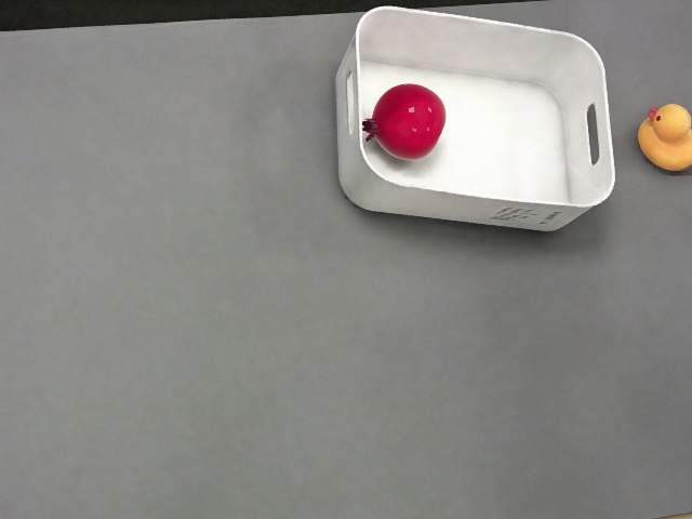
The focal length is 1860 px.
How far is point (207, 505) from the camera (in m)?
1.711
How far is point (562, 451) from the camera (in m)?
1.855
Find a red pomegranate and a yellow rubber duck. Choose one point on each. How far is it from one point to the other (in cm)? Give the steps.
Red pomegranate: at (418, 122), depth ≈ 186.9 cm
Yellow rubber duck: at (673, 125), depth ≈ 199.1 cm
Difference in the image plane ≈ 27.7 cm
Depth difference = 199.1 - 186.9 = 12.2 cm
Distance = √(difference in the image plane² + depth difference²) = √(27.7² + 12.2²) = 30.3 cm
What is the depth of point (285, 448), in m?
1.760
